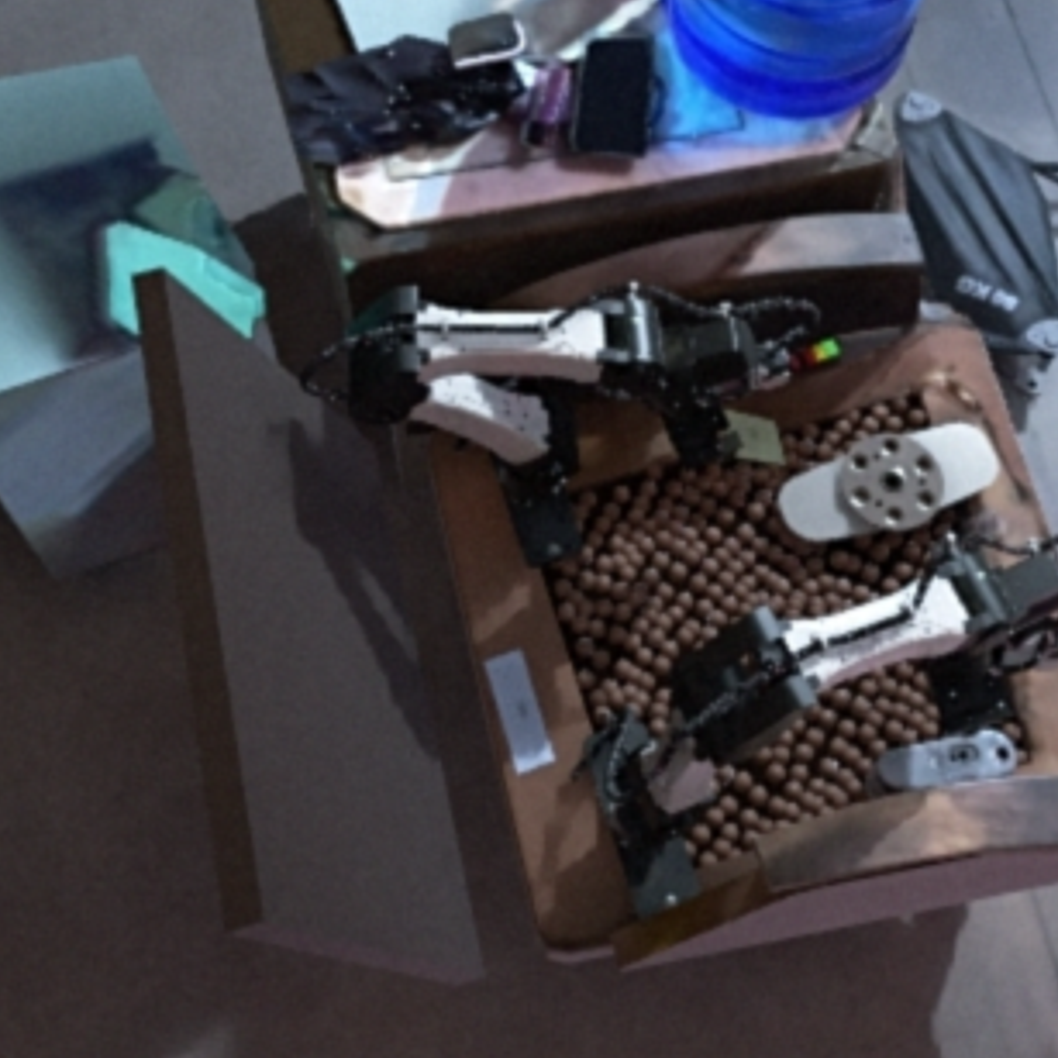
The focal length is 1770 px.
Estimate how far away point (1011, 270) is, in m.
2.52
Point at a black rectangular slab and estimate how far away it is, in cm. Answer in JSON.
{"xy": [625, 132], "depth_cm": 193.8}
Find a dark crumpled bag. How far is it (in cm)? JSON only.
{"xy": [353, 129], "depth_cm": 195.0}
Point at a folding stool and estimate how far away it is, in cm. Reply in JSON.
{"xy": [963, 174], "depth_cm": 260.2}
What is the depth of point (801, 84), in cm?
188.9
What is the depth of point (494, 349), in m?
1.69
